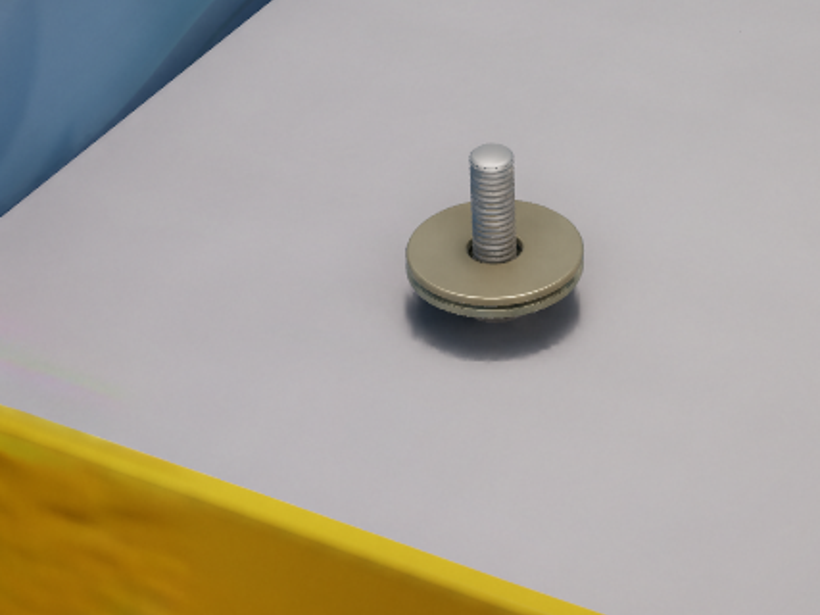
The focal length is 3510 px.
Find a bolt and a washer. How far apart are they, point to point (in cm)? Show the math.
Bolt: pixel (496, 198), depth ≈ 62.7 cm
Washer: pixel (490, 285), depth ≈ 62.7 cm
Offset in the image plane ≈ 1.5 cm
Depth offset = 62.7 - 62.7 = 0.0 cm
Total distance = √(offset in the image plane² + depth offset²) = √(1.5² + 0.0²) = 1.5 cm
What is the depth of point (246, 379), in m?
0.63
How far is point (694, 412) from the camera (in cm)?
61.6
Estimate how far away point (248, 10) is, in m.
0.76
